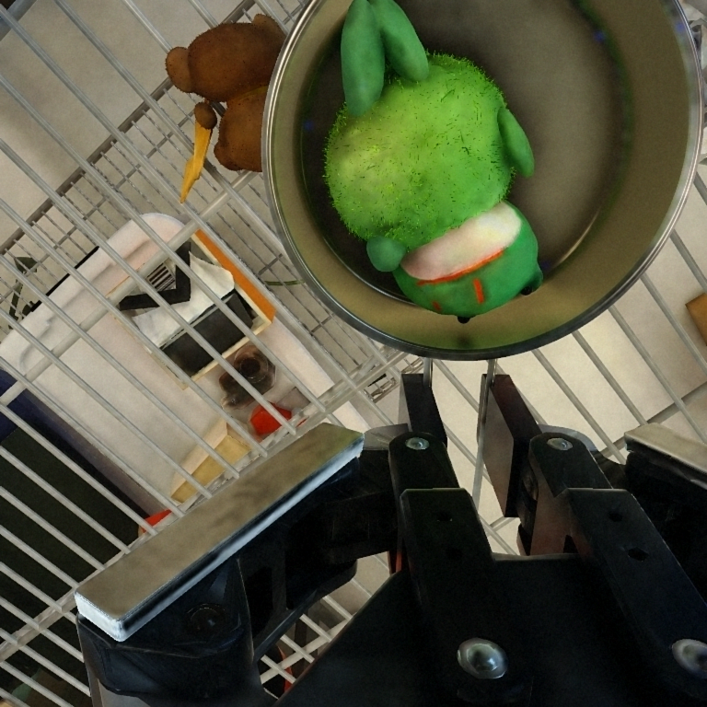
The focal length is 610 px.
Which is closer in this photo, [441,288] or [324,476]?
[324,476]

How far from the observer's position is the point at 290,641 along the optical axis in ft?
1.21

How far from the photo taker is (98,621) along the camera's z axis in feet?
0.26

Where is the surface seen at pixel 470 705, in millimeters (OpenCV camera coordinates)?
(13, 39, 67)

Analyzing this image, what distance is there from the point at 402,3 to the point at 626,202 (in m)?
0.07

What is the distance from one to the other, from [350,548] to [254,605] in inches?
0.87

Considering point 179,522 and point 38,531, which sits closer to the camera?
point 179,522

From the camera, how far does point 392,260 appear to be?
5.74 inches

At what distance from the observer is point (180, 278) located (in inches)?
25.44

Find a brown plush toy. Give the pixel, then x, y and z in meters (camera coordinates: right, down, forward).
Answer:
(218, 53), at (-0.048, -0.108, 0.220)

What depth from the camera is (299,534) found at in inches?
4.78

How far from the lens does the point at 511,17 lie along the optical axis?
5.92 inches

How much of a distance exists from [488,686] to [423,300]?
0.10 meters

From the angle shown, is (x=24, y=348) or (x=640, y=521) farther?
(x=24, y=348)

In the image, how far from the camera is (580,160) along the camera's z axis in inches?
6.42

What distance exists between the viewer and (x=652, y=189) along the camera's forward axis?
149 mm

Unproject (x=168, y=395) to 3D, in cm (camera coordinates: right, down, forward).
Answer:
(-23.3, 5.3, 77.5)

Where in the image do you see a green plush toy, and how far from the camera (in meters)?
[415,194], 0.136 meters

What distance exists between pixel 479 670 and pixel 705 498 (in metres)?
0.06
